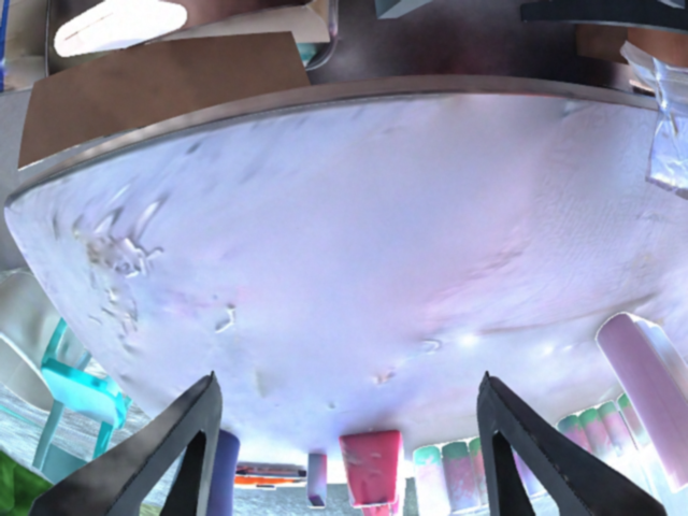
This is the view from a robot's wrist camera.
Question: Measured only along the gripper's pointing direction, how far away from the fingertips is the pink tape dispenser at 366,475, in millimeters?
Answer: Roughly 95 millimeters ahead of the tips.

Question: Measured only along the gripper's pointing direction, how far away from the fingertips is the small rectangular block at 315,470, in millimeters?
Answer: Roughly 129 millimeters ahead of the tips.

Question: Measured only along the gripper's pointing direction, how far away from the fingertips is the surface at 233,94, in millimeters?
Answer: Roughly 267 millimeters ahead of the tips.

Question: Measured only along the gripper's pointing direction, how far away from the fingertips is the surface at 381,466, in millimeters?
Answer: Roughly 105 millimeters ahead of the tips.

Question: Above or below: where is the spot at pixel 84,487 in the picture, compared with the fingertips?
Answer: The spot at pixel 84,487 appears below the fingertips in the picture.

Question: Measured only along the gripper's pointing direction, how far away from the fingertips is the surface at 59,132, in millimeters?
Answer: Roughly 264 millimeters ahead of the tips.

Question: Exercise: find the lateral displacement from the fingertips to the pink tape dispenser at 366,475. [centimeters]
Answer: Roughly 2.3 centimeters to the right.

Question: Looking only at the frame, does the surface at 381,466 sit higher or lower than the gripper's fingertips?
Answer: In the frame, the surface at 381,466 appears lower than the gripper's fingertips.

